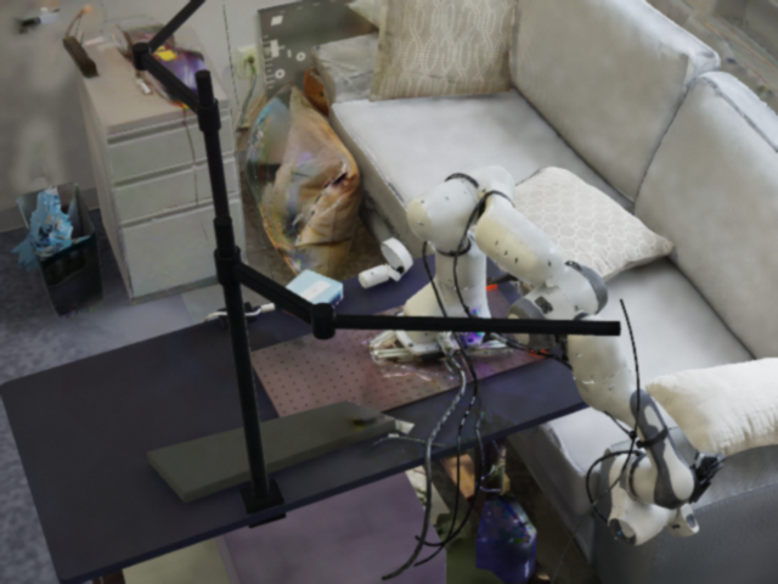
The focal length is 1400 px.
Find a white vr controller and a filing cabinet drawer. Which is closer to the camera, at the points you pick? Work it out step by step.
White vr controller: pixel (393, 251), depth ≈ 333.3 cm
Filing cabinet drawer: pixel (145, 155), depth ≈ 416.0 cm
Comparison: 333.3 < 416.0
Answer: white vr controller
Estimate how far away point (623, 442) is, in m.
3.292
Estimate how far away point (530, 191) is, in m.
3.950
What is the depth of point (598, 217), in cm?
383.2
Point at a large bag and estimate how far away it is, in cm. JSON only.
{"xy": [296, 198], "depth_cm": 439.4}
